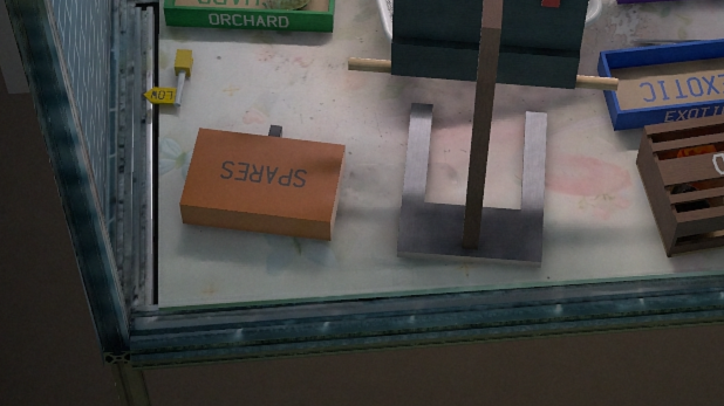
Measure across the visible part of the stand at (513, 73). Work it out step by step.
Physical size ≈ 40.1 cm
Opposite edges: (347, 61), (618, 81)
Size in the image = √((618 − 347)² + (81 − 61)²) = 272 px
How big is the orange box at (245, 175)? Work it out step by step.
Physical size ≈ 22.7 cm
Opposite edges: (188, 169), (340, 187)
Size in the image = √((340 − 188)² + (187 − 169)²) = 153 px
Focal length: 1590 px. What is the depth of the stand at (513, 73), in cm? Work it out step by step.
Depth = focal length × physical size ÷ size in the image = 1590 × 40.1 ÷ 272 = 234.4 cm
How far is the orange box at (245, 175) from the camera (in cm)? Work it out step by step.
Depth = focal length × physical size ÷ size in the image = 1590 × 22.7 ÷ 153 = 235.9 cm
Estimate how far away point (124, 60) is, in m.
2.595
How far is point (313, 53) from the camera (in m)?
2.568
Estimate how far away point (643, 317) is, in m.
2.331
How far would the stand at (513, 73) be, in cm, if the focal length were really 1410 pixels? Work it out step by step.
Depth = focal length × physical size ÷ size in the image = 1410 × 40.1 ÷ 272 = 207.9 cm
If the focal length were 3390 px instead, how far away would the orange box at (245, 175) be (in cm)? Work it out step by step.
Depth = focal length × physical size ÷ size in the image = 3390 × 22.7 ÷ 153 = 503.0 cm
